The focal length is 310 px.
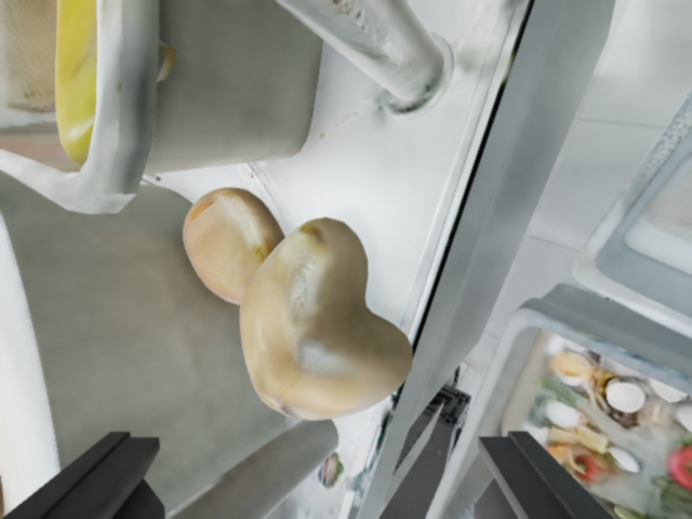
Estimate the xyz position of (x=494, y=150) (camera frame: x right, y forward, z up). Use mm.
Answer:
(64, 133, 47)

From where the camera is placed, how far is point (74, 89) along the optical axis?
0.090m

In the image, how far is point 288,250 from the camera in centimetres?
11.8

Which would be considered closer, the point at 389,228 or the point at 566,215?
the point at 389,228

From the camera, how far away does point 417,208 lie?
0.137 m

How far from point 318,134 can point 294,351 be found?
4.51 inches

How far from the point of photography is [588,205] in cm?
76.3

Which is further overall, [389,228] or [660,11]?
[660,11]

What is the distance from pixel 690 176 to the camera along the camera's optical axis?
1.197 ft

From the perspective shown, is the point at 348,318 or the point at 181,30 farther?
the point at 348,318

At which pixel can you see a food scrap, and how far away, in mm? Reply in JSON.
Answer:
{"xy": [580, 456], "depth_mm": 494}

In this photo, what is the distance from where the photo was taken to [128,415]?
0.428 ft

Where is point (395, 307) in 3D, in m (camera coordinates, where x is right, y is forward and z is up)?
(0.024, 0.148, -0.023)

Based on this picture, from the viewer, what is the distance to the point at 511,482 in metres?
0.060

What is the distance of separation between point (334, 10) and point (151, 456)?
0.116 metres

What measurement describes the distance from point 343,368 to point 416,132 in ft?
0.337

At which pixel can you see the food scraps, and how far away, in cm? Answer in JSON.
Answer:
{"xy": [546, 383], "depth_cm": 52.2}

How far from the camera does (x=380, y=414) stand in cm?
16.1

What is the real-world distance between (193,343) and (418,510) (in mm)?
688
